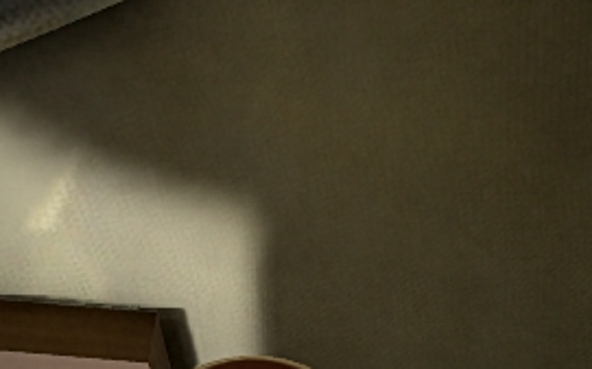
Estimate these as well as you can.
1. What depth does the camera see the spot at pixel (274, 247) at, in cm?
~14.6 centimeters
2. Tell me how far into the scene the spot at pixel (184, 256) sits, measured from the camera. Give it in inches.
~5.7 inches
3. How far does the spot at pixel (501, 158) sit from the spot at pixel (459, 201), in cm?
~1.0 centimeters
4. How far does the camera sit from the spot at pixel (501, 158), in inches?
~5.6 inches
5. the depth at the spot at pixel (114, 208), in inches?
~5.5 inches
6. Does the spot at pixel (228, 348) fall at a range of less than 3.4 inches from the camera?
no
